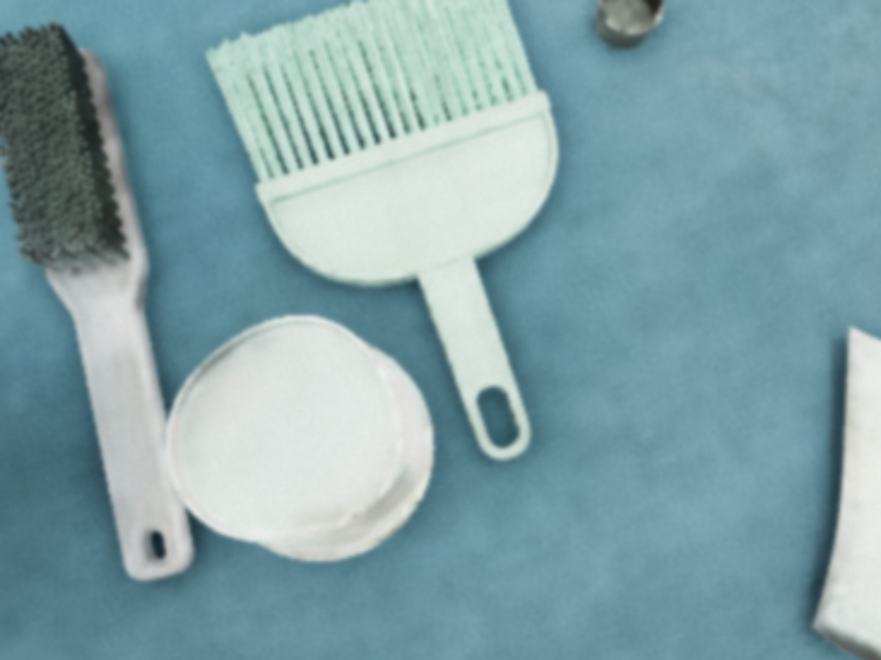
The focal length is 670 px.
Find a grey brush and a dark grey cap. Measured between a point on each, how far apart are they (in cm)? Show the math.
Grey brush: at (95, 268), depth ≈ 25.5 cm
Dark grey cap: at (624, 3), depth ≈ 27.3 cm
Gap in the image plane ≈ 23.5 cm
Depth gap = 27.3 - 25.5 = 1.8 cm
Distance = √(gap in the image plane² + depth gap²) = √(23.5² + 1.8²) = 23.6 cm
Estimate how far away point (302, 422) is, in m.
0.17
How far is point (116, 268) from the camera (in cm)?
25.5
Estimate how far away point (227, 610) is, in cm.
25.4
